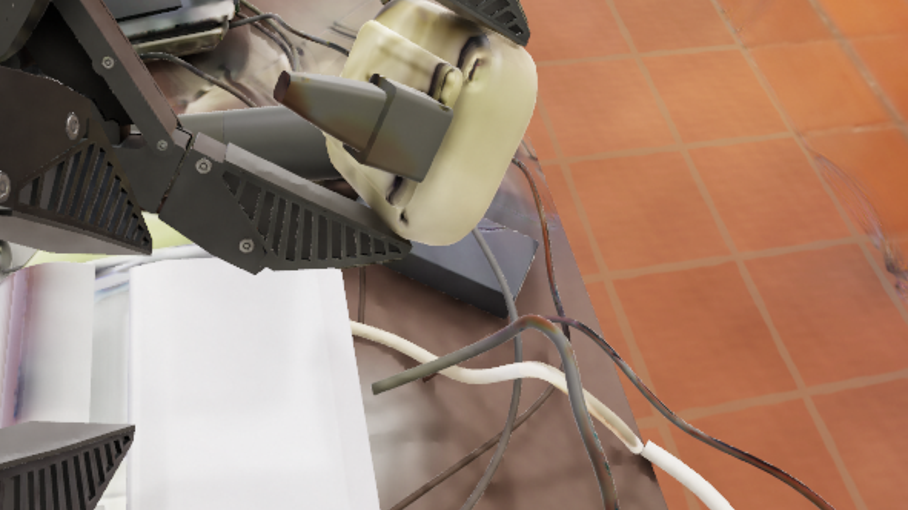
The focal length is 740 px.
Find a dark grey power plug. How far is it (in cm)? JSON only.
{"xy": [397, 123], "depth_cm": 21.0}
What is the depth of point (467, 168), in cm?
22.2
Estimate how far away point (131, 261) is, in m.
0.310
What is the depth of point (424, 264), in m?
0.442
